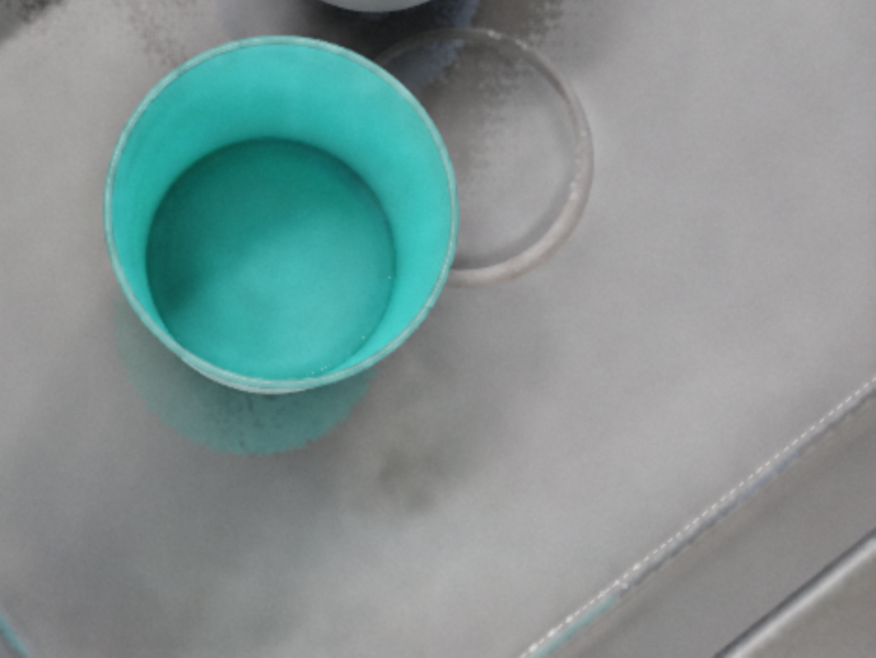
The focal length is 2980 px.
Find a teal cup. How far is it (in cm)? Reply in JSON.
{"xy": [221, 206], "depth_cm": 47.0}
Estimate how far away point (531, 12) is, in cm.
47.9
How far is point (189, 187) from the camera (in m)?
0.47
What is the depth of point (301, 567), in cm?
46.4
